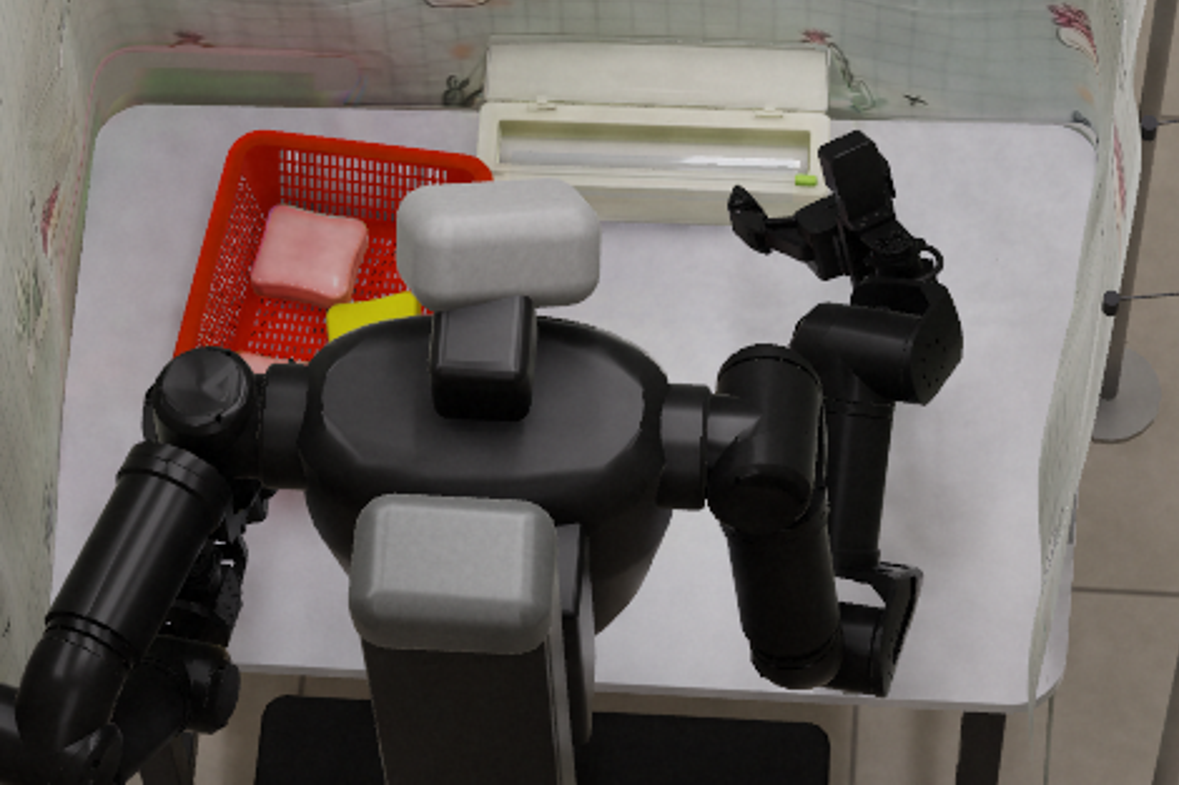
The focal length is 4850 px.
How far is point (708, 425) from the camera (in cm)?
393.0
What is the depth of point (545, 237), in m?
3.859
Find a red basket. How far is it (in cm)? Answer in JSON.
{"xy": [264, 186], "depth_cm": 463.7}
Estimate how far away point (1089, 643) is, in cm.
528.0
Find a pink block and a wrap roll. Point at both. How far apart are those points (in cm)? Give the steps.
Pink block: pixel (294, 264), depth ≈ 460.9 cm
Wrap roll: pixel (505, 141), depth ≈ 465.1 cm
Offset across the image ≈ 23.0 cm
Depth offset = 465.1 - 460.9 = 4.2 cm
Distance = √(offset across the image² + depth offset²) = √(23.0² + 4.2²) = 23.4 cm
